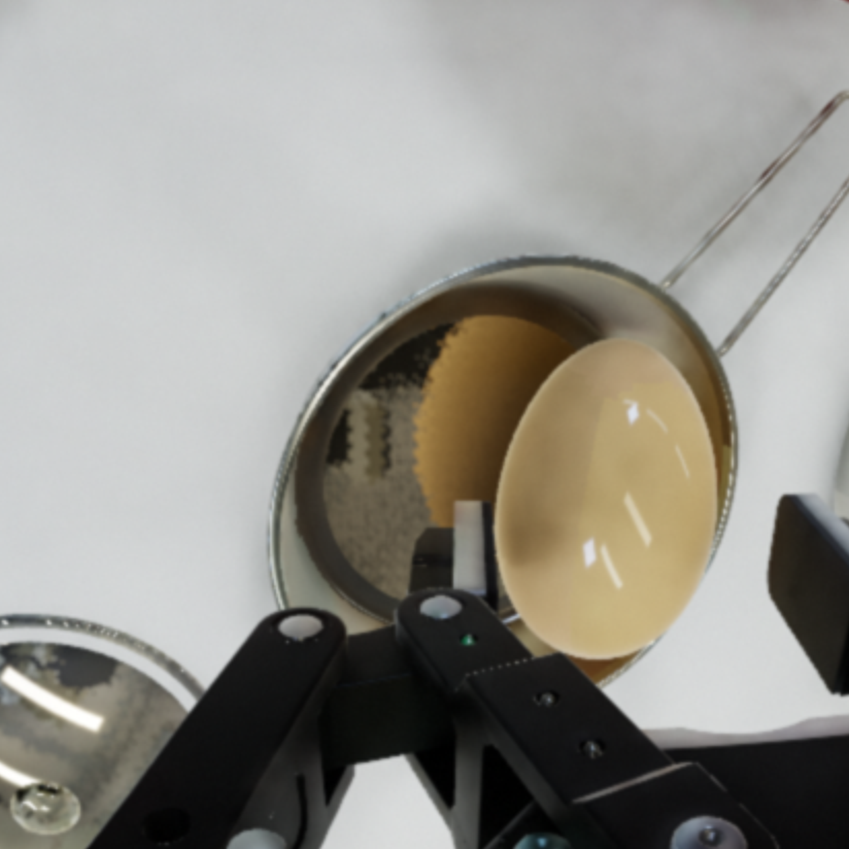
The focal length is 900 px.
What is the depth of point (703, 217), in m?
0.197
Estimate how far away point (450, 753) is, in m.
0.116
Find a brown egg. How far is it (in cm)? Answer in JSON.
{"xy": [580, 575], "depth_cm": 16.0}
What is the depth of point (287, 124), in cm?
16.0
